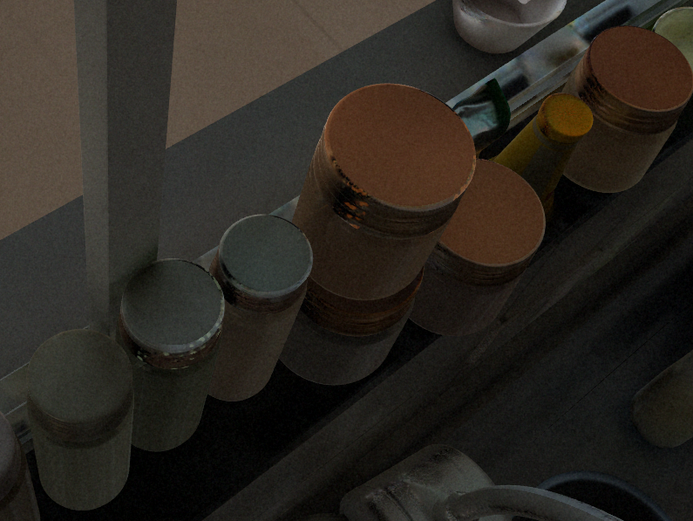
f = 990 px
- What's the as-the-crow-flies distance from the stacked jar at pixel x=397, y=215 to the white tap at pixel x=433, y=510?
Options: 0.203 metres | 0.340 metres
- 0.340 metres
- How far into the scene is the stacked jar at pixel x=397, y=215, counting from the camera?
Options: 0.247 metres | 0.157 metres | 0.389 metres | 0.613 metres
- 0.389 metres
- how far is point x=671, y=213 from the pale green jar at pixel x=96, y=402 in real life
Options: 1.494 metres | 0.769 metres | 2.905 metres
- 0.769 metres
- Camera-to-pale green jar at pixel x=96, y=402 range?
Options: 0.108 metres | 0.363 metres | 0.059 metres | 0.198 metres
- 0.363 metres
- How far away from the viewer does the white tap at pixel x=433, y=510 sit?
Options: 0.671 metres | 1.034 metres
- 0.671 metres
